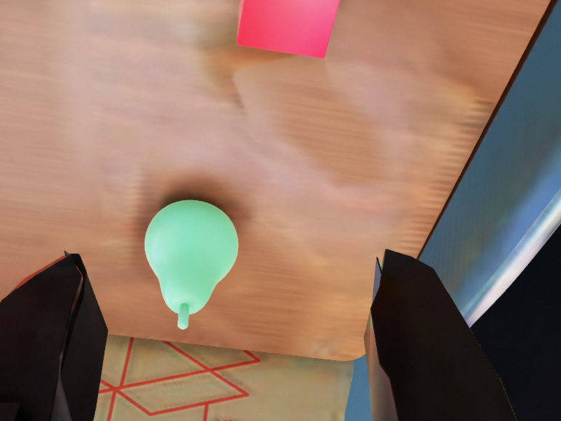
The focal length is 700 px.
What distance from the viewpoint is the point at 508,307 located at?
2.566 ft

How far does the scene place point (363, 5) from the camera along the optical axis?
25.0 cm

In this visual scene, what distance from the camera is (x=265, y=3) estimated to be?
0.715 ft

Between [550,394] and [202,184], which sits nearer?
[202,184]

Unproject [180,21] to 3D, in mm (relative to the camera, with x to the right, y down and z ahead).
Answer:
(-36, -68, 253)

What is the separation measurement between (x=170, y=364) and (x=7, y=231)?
11.8cm

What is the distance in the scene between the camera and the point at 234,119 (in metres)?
0.284

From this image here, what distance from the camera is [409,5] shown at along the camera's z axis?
0.820 ft

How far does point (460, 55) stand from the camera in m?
0.264

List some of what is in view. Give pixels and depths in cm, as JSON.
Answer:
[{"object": "green pear", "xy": [195, 237], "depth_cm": 29.2}]

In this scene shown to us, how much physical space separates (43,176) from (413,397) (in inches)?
9.43

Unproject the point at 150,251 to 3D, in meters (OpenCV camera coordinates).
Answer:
(-0.055, 0.017, 0.299)

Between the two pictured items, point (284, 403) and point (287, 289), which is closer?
point (287, 289)

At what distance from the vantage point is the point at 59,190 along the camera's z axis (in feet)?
1.017

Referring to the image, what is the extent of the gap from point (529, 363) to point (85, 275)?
82.6cm

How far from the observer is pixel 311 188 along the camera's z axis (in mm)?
311

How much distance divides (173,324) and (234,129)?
0.451ft
